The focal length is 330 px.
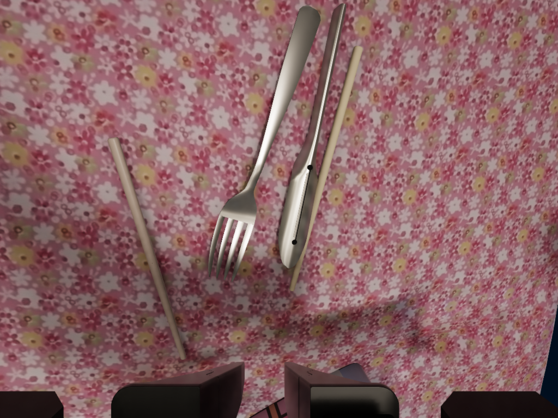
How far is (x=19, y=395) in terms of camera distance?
10.2 cm

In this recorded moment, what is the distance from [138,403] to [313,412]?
57mm

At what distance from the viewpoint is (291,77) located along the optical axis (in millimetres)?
225

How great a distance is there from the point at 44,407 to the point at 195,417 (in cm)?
4.4

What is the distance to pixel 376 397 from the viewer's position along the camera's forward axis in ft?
0.355

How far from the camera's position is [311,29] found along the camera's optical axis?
22.3 centimetres

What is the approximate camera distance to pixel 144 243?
8.92 inches

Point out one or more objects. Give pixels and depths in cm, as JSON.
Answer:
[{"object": "silver metal utensil", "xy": [303, 173], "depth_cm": 24.2}, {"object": "steel fork", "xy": [301, 39], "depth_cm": 22.2}, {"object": "beige chopstick", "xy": [161, 285], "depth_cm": 23.8}]

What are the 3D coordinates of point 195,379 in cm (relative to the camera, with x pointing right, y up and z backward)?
(-3.0, -6.1, -12.0)

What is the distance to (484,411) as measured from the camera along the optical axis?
94mm

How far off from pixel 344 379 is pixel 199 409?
0.051m

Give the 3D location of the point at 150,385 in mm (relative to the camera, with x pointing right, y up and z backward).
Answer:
(-42, -58, -109)

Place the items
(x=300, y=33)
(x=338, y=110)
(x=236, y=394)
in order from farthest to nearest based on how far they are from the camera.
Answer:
(x=338, y=110) > (x=300, y=33) > (x=236, y=394)

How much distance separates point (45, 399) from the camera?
0.328ft

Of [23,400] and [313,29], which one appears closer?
[23,400]

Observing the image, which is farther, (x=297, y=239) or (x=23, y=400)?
(x=297, y=239)

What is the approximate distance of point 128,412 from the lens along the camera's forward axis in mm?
108
